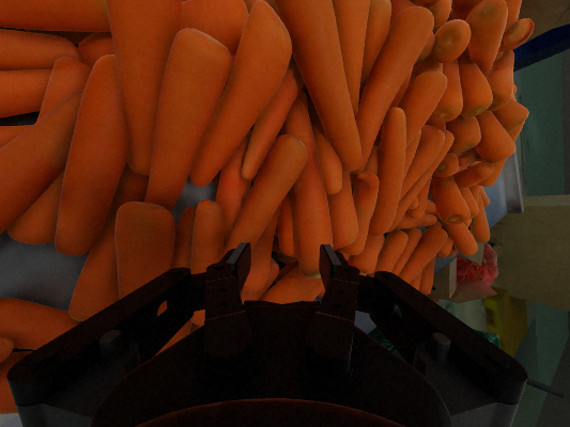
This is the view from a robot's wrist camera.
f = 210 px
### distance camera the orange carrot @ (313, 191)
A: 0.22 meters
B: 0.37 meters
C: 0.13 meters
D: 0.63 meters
A

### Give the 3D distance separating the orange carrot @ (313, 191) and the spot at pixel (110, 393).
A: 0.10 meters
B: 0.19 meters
B

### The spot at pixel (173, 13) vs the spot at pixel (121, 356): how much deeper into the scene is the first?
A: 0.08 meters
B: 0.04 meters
A

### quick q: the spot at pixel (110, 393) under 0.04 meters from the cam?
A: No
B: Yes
A

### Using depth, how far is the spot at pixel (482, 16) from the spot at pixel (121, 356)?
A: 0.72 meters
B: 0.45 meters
B

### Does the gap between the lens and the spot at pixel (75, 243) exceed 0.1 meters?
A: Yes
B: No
A

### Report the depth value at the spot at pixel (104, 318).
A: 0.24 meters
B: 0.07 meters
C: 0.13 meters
B

